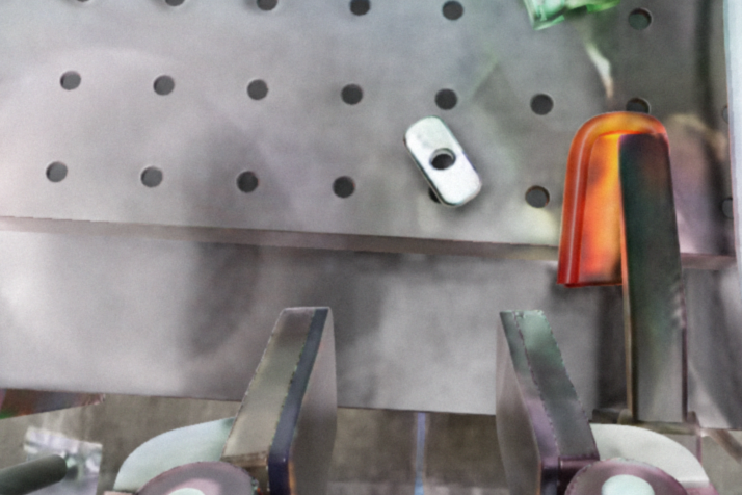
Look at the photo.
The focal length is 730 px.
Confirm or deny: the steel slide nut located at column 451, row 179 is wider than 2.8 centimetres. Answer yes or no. No
